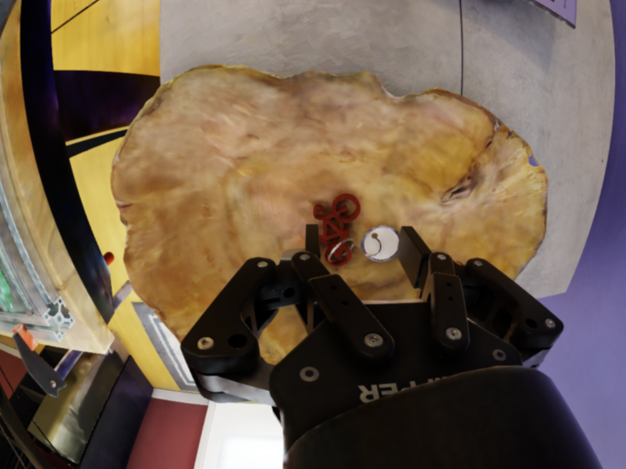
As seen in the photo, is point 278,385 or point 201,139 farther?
point 201,139

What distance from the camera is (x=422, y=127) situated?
0.151 meters

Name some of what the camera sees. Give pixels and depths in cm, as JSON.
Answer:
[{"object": "small white disc", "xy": [378, 252], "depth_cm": 20.9}, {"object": "red bicycle key fob", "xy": [344, 234], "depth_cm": 20.4}]

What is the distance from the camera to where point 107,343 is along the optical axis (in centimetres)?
27.2

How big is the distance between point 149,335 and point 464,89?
1651 millimetres

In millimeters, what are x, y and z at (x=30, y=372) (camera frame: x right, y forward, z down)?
(-347, 188, 167)

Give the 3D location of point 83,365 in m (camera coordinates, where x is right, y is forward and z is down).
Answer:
(-1.222, 1.031, 0.689)

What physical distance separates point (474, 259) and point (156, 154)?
190 mm

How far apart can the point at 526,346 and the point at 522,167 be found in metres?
0.132

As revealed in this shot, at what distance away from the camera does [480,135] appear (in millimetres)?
141

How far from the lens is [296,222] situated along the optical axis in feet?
0.671

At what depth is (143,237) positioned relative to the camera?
169 mm

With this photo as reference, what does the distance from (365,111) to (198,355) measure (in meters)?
0.144

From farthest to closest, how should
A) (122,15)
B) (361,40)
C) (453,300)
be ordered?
(122,15) > (361,40) > (453,300)

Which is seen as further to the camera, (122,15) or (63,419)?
(63,419)

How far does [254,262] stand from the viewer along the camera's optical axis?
0.118 m

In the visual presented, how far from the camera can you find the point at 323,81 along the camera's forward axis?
13.4cm

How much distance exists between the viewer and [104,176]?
0.928m
